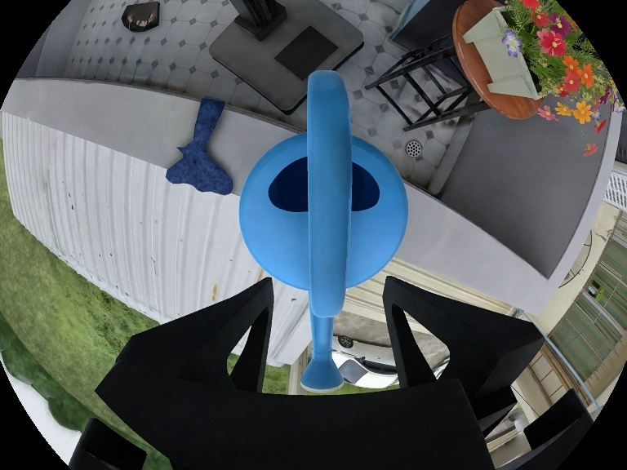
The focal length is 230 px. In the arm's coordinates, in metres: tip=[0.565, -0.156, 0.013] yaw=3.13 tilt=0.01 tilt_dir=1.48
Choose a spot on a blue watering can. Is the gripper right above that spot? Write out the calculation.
Blue watering can: pixel (324, 225)
Where the gripper would land: (328, 277)
Offset right in the picture ≈ -0.002 m
Offset up in the picture ≈ 0.029 m
Picture right, in the arm's axes = (cos(yaw), sin(yaw)) = (cos(3.13), sin(3.13)) = (-1.000, 0.012)
Picture up, in the arm's axes = (-sin(yaw), cos(yaw)) = (-0.012, -1.000)
Move = offset right × picture right + offset up × picture up = -0.002 × (-1.000, 0.012) + 0.029 × (-0.012, -1.000) = (0.002, -0.029) m
Goal = tip + move = (0.565, -0.156) + (0.002, -0.029) = (0.567, -0.185) m
Distance to move = √(0.002² + (-0.029)²) = 0.029 m
Lined up (within 0.02 m)? 0.029 ≥ 0.02, so no
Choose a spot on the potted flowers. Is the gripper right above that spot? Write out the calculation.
Potted flowers: pixel (510, 60)
Where the gripper would land: (328, 277)
Offset right in the picture ≈ 0.312 m
Offset up in the picture ≈ 0.246 m
Picture right, in the arm's axes = (cos(yaw), sin(yaw)) = (cos(3.13), sin(3.13)) = (-1.000, 0.012)
Picture up, in the arm's axes = (-sin(yaw), cos(yaw)) = (-0.012, -1.000)
Move = offset right × picture right + offset up × picture up = 0.312 × (-1.000, 0.012) + 0.246 × (-0.012, -1.000) = (-0.315, -0.242) m
Goal = tip + move = (0.565, -0.156) + (-0.315, -0.242) = (0.250, -0.398) m
Distance to move = √((-0.315)² + (-0.242)²) = 0.397 m
Lined up (within 0.02 m)? 0.397 ≥ 0.02, so no
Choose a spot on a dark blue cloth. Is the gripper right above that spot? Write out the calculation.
Dark blue cloth: pixel (190, 166)
Where the gripper would land: (328, 277)
Offset right in the picture ≈ -0.166 m
Offset up in the picture ≈ 0.042 m
Picture right, in the arm's axes = (cos(yaw), sin(yaw)) = (cos(3.13), sin(3.13)) = (-1.000, 0.012)
Picture up, in the arm's axes = (-sin(yaw), cos(yaw)) = (-0.012, -1.000)
Move = offset right × picture right + offset up × picture up = -0.166 × (-1.000, 0.012) + 0.042 × (-0.012, -1.000) = (0.165, -0.044) m
Goal = tip + move = (0.565, -0.156) + (0.165, -0.044) = (0.730, -0.200) m
Distance to move = √(0.165² + (-0.044)²) = 0.171 m
Lined up (within 0.02 m)? 0.171 ≥ 0.02, so no
